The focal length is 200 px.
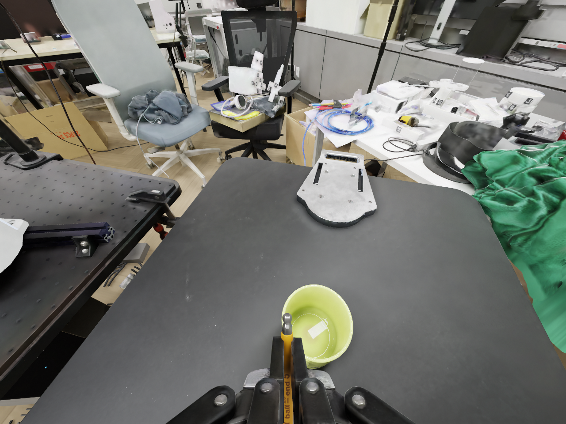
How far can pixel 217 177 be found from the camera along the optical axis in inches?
22.81

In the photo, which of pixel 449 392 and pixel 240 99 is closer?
pixel 449 392

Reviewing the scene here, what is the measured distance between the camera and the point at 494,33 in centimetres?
116.6

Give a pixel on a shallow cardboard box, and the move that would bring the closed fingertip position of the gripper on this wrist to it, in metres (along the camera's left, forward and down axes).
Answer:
(268, 109), offset (0.100, 1.247, -0.785)

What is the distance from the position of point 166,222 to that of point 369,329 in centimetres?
50.3

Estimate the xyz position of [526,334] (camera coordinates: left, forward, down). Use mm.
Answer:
(-378, 317, 190)

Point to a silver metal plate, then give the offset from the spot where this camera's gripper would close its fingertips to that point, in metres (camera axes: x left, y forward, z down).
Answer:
(322, 202), offset (-0.089, 0.348, -0.112)

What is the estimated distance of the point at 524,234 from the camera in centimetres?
44.2

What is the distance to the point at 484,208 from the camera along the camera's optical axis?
512 mm

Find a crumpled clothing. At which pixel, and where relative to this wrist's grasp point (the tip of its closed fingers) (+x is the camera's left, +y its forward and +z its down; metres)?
(178,104), offset (0.702, 1.233, -0.814)

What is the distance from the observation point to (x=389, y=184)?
1.812ft

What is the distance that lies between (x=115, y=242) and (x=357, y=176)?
1.875ft

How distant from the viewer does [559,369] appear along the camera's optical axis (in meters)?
0.288

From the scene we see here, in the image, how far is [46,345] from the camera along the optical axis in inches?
12.37

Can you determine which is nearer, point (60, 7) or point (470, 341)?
point (470, 341)

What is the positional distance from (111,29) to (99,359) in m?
1.856

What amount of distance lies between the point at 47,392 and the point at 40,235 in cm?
25.7

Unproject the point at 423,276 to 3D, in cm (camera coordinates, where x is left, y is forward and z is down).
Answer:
(-26.1, 38.0, 12.1)

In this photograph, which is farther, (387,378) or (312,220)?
(312,220)

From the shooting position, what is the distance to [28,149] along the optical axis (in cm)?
55.1
